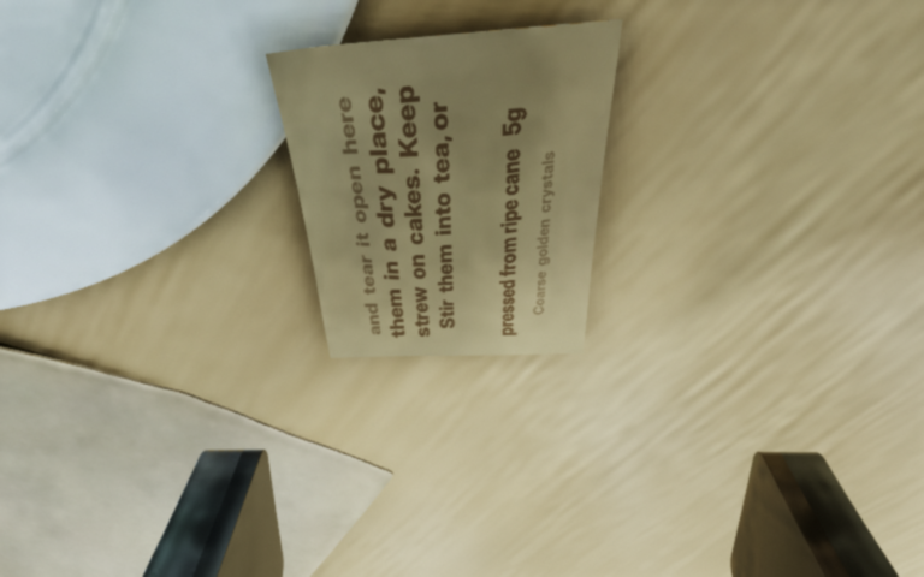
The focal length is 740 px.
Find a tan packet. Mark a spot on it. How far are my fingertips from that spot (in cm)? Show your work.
Where the fingertips would meet: pixel (505, 480), depth ≈ 10.0 cm
Tan packet: pixel (504, 180), depth ≈ 10.9 cm
Ahead = object depth - fingertip depth = 10.9 - 10.0 = 0.9 cm
Right of the fingertips ≈ 0.0 cm
Down from the fingertips ≈ -4.2 cm
Total distance = sqrt(ahead^2 + right^2 + down^2) = sqrt(0.9^2 + 0.0^2 + (-4.2)^2) = 4.3 cm
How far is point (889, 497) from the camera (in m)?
0.168
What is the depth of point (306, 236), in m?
0.122
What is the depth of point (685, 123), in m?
0.109
